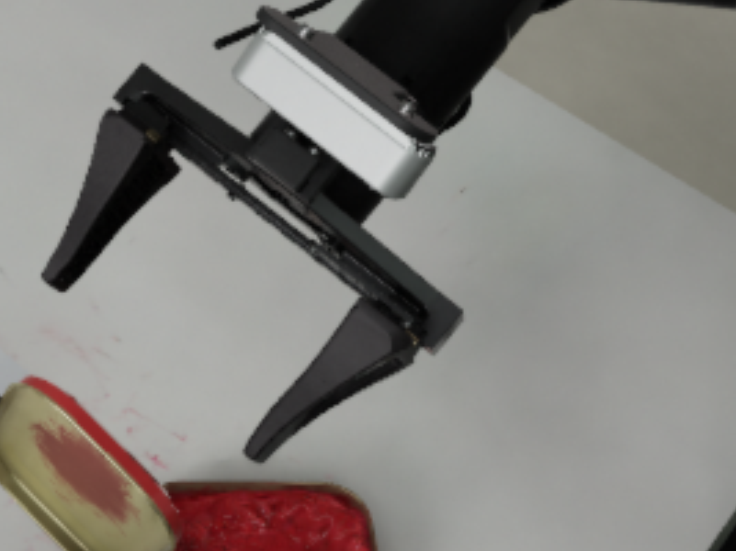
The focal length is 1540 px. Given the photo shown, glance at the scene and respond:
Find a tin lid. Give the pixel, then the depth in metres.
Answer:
(128, 511), 0.596 metres

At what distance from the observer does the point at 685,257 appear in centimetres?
108.8

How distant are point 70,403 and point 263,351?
0.418 m

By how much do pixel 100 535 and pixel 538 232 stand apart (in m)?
0.508

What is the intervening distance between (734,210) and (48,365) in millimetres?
510

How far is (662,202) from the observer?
111.9 cm

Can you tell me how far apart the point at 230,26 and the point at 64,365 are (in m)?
0.344

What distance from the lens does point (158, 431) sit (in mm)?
901

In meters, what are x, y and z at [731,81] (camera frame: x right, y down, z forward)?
(0.279, -0.151, 1.230)

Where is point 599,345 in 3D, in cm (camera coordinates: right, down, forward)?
(14.7, 4.5, 101.8)

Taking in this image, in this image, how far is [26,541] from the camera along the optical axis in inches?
32.87

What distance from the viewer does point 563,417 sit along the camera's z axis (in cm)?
97.3

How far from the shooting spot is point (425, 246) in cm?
104.3

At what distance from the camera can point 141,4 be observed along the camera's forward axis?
3.758 ft

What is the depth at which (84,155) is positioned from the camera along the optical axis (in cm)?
103.2
